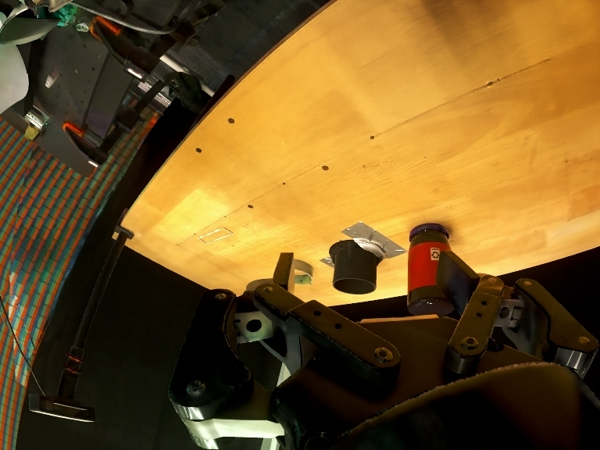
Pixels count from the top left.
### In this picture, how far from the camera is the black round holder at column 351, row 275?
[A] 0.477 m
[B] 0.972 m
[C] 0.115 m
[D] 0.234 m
A

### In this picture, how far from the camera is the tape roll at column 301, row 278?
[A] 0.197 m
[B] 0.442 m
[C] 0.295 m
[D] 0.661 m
D

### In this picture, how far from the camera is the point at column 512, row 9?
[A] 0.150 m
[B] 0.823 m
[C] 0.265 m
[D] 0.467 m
A

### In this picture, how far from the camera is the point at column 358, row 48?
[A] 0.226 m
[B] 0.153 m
A

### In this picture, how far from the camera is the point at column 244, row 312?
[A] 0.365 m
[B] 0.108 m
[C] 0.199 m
B

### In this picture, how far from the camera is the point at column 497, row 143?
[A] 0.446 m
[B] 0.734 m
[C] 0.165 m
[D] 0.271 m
D

